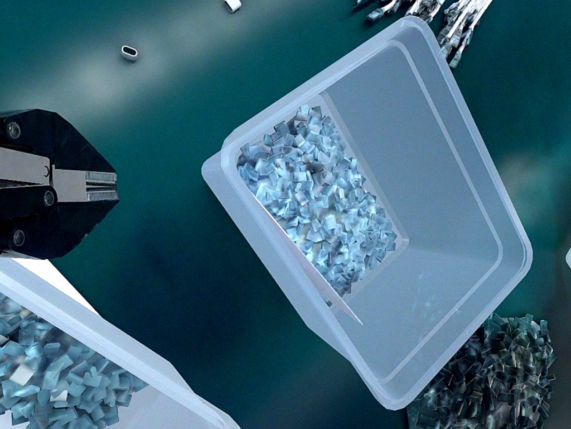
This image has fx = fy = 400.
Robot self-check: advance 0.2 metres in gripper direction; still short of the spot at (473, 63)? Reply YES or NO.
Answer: YES
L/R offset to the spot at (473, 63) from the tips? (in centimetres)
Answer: Around 25.5 centimetres to the right.
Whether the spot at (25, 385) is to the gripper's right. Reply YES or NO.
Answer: NO
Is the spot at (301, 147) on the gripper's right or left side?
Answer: Going by the photo, right.
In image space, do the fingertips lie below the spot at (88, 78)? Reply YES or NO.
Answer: YES.
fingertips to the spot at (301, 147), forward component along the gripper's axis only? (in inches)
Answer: I'd say 7.4 inches.
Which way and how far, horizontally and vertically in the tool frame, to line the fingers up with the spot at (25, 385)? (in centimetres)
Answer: Go 9.1 centimetres to the left and 12.5 centimetres down.
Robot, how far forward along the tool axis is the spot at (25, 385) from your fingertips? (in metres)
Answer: 0.078 metres from the fingertips.
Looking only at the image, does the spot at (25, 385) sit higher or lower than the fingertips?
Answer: The spot at (25, 385) is lower in the image.
